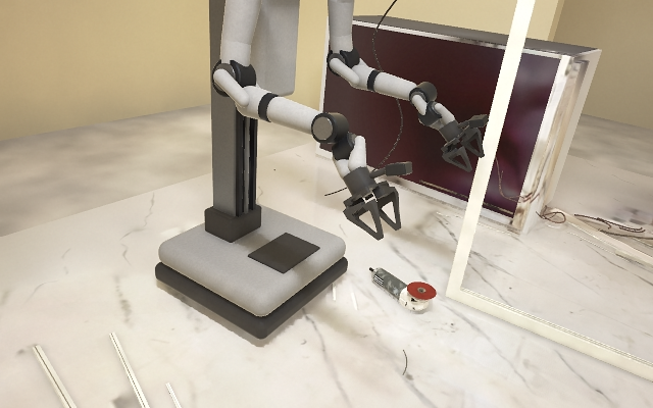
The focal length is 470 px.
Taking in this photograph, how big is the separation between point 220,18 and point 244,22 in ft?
1.037

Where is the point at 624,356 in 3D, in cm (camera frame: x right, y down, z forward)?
(93.7, 47.9, 148.6)

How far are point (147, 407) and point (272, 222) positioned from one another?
0.743 m

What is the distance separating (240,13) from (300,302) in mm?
871

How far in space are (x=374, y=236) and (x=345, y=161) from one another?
0.172m

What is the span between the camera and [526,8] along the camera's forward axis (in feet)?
4.224

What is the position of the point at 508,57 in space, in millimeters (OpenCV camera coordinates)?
(521, -419, 1353)

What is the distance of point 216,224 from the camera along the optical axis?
158.2 centimetres

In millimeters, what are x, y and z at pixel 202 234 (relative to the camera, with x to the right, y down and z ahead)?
(-423, 103, 1614)

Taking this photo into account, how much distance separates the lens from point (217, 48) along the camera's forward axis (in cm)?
136.1

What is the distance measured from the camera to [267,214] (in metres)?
1.780

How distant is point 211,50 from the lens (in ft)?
4.518

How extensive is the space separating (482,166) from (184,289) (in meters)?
1.028

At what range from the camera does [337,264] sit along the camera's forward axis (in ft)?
5.503

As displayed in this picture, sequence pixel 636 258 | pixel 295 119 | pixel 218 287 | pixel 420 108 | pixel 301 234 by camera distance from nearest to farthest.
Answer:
1. pixel 295 119
2. pixel 420 108
3. pixel 218 287
4. pixel 301 234
5. pixel 636 258

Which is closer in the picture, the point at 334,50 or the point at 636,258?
the point at 334,50

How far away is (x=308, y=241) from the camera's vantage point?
1.633 metres

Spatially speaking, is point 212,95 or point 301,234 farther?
point 301,234

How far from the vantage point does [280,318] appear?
1.423 metres

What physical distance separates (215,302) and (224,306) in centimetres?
3.7

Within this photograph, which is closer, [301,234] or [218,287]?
[218,287]

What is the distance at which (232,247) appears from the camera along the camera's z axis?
1.556 metres

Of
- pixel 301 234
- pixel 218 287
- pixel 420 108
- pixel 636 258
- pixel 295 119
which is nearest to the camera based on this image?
pixel 295 119
